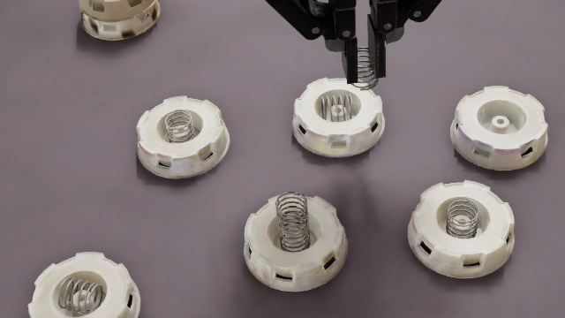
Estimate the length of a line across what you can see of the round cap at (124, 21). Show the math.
True size: about 6.2 cm
Edges: (82, 25), (157, 19)
Size in pixels = sqrt((157 - 82)^2 + (25 - 19)^2) = 75 px
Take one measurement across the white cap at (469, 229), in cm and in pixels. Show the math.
True size: about 6.4 cm
Edges: (407, 229), (513, 229)
Size in pixels = 513 - 407 = 106 px
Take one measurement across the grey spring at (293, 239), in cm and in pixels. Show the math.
True size: about 1.9 cm
Edges: (280, 242), (309, 237)
Size in pixels = sqrt((309 - 280)^2 + (242 - 237)^2) = 29 px
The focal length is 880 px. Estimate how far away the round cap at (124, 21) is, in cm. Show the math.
Distance from the camera = focal length * true size / size in pixels = 880 * 6.2 / 75 = 72.7 cm
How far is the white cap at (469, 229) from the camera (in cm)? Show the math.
Distance from the camera = focal length * true size / size in pixels = 880 * 6.4 / 106 = 53.1 cm
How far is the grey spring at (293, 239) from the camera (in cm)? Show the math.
Distance from the camera = focal length * true size / size in pixels = 880 * 1.9 / 29 = 57.7 cm
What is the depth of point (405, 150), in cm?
60.2
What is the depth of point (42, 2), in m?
0.75
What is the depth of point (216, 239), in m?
0.56
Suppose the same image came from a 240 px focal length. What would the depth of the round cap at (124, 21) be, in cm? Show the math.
Distance from the camera = focal length * true size / size in pixels = 240 * 6.2 / 75 = 19.8 cm
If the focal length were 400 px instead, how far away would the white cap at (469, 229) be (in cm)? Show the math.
Distance from the camera = focal length * true size / size in pixels = 400 * 6.4 / 106 = 24.2 cm
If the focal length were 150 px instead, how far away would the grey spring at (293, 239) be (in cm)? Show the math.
Distance from the camera = focal length * true size / size in pixels = 150 * 1.9 / 29 = 9.8 cm
